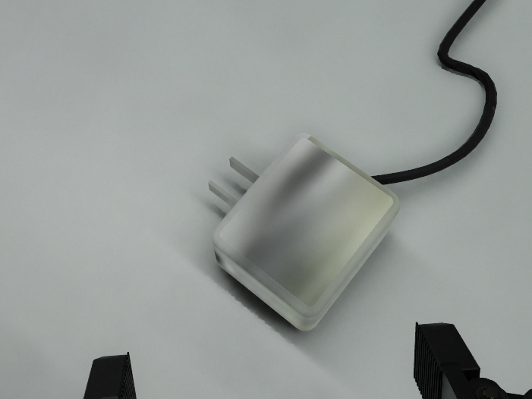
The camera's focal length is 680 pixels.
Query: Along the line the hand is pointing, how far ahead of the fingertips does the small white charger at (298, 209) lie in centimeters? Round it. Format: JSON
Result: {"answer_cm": 7}
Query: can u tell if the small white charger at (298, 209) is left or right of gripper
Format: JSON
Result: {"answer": "right"}
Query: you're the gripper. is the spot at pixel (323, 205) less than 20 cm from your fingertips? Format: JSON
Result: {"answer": true}
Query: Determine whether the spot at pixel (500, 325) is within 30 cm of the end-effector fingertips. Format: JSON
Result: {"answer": true}
